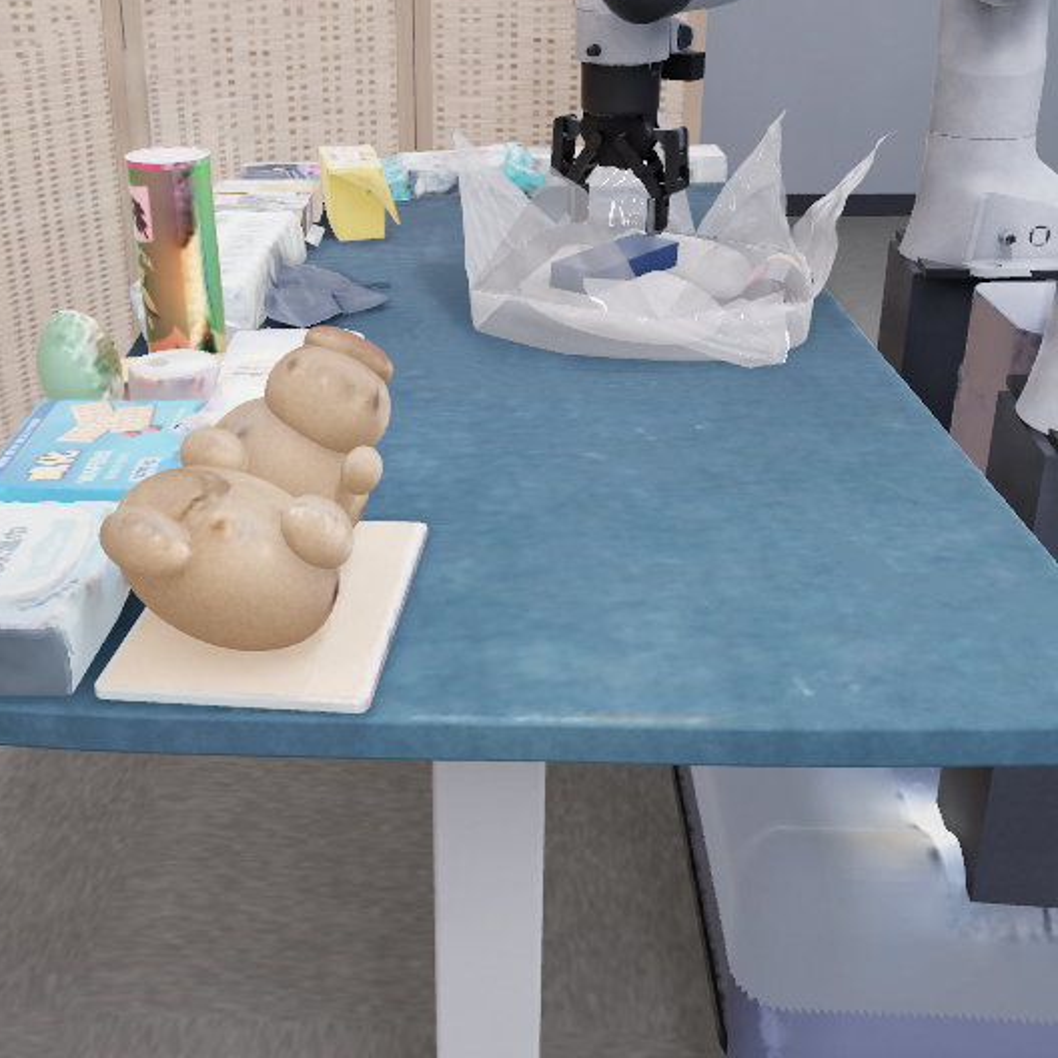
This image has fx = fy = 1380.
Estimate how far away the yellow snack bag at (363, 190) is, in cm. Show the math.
True size ≈ 8.1 cm
Edges: (325, 196), (388, 187)
Size in the image = √((388 − 325)² + (196 − 187)²) = 64 px
Distance from the camera = focal length × true size / size in the image = 1380 × 8.1 / 64 = 174.7 cm
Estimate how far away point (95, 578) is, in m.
0.807
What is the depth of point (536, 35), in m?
2.281
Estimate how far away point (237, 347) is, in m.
1.095
